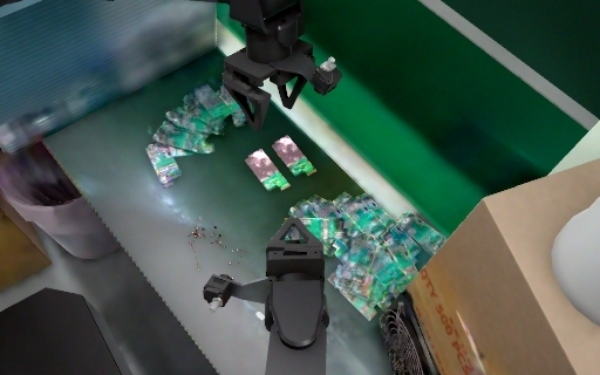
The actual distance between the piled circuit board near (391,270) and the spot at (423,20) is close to 61.7 centimeters.
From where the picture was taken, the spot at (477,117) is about 100.1 centimeters away.
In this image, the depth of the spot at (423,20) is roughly 112.7 centimeters.
